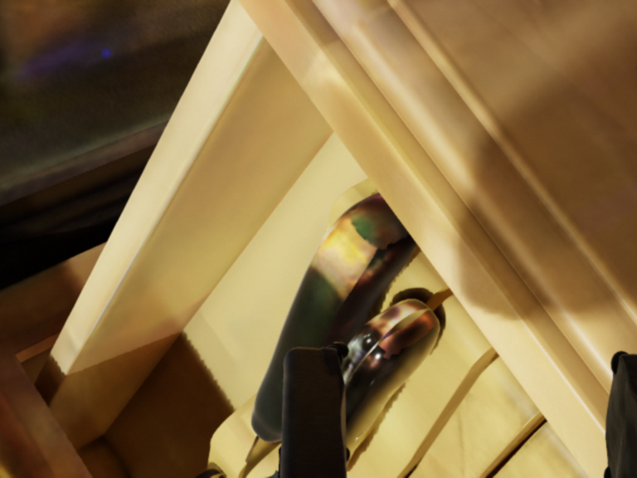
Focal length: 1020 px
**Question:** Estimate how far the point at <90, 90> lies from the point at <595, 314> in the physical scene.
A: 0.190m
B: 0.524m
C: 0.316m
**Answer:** C: 0.316m

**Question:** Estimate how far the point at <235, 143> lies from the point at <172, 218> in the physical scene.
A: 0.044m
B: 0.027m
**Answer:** A: 0.044m

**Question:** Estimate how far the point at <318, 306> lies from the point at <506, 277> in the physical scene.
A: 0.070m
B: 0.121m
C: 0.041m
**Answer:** B: 0.121m

